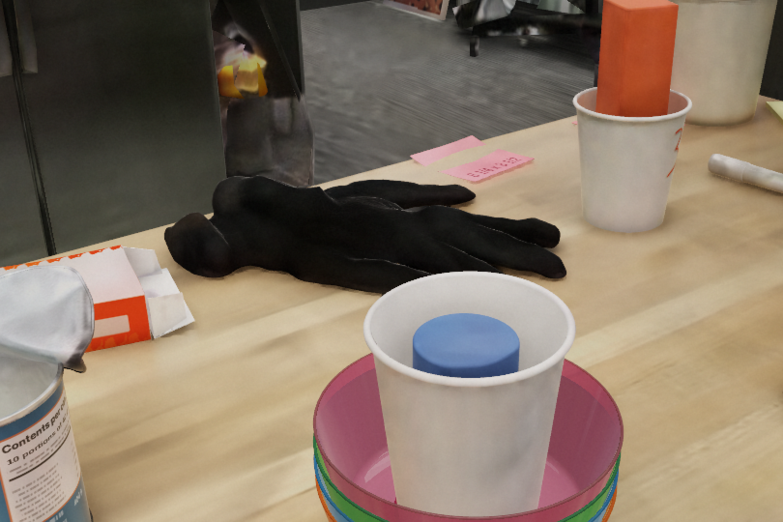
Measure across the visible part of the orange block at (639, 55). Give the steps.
True size ≈ 5.0 cm
Opposite edges: (599, 52), (672, 58)
Size in pixels = sqrt((672 - 599)^2 + (58 - 52)^2) = 73 px
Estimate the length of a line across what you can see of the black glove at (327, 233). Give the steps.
True size ≈ 27.1 cm
Opposite edges: (165, 229), (558, 241)
Size in pixels = sqrt((558 - 165)^2 + (241 - 229)^2) = 393 px
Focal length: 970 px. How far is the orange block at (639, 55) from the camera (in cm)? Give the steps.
Distance from the camera = focal length * true size / size in pixels = 970 * 5.0 / 73 = 66.4 cm
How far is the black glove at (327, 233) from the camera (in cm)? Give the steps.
Distance from the camera = focal length * true size / size in pixels = 970 * 27.1 / 393 = 66.9 cm
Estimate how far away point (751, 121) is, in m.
0.894
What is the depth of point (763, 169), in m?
0.748
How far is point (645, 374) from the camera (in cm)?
53.2
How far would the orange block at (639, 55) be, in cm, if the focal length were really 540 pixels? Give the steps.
Distance from the camera = focal length * true size / size in pixels = 540 * 5.0 / 73 = 37.0 cm
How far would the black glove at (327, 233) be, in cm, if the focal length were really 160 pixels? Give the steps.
Distance from the camera = focal length * true size / size in pixels = 160 * 27.1 / 393 = 11.0 cm
